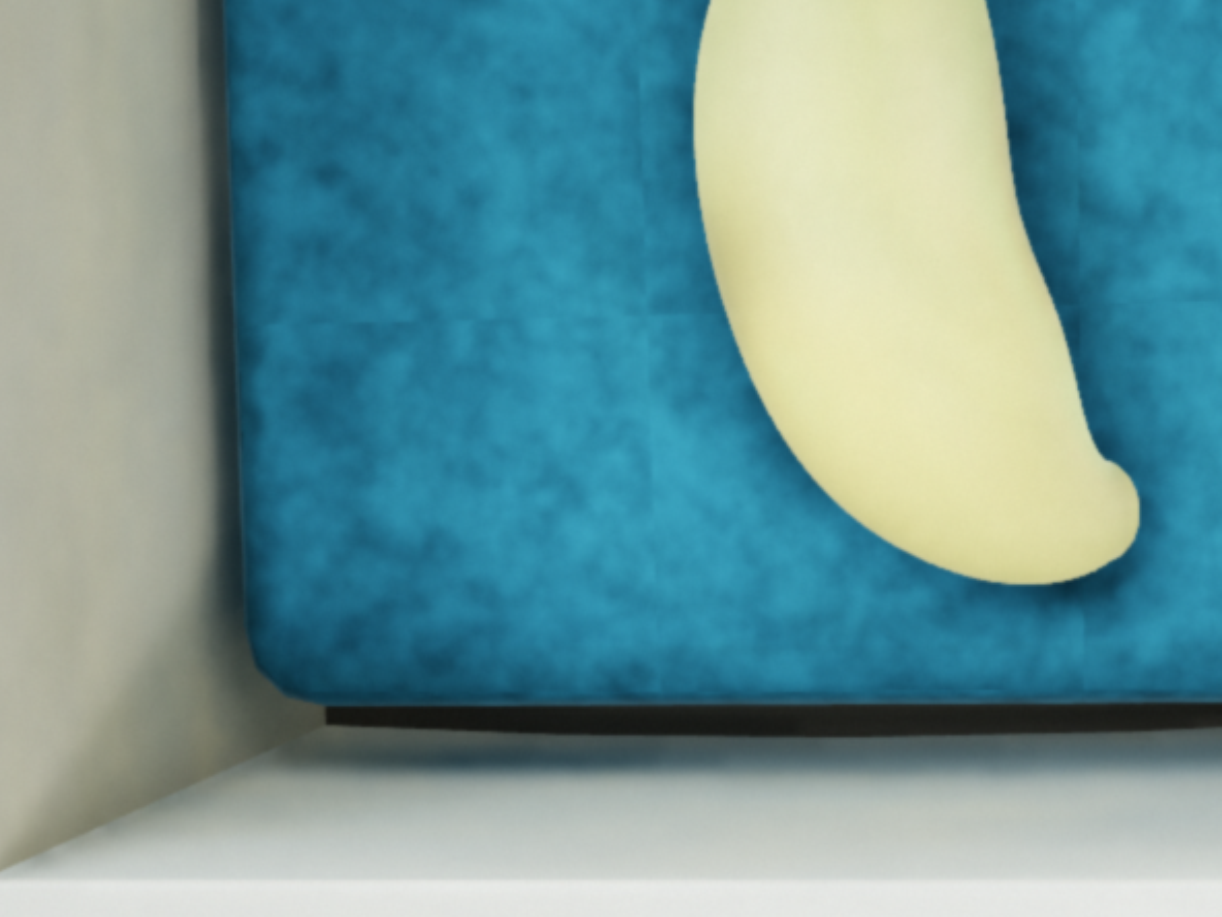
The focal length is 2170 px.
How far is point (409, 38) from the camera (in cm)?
16.8
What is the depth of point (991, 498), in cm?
15.4
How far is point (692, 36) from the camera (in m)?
0.167
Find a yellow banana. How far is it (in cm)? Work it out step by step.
Position in the image: (870, 310)
Edges: (698, 184), (1005, 124)
Apparent size = √((1005 - 698)² + (184 - 124)²) = 313 px
Real size ≈ 2.2 cm
Distance from the camera = focal length × real size / apparent size = 2170 × 2.2 / 313 = 15.3 cm
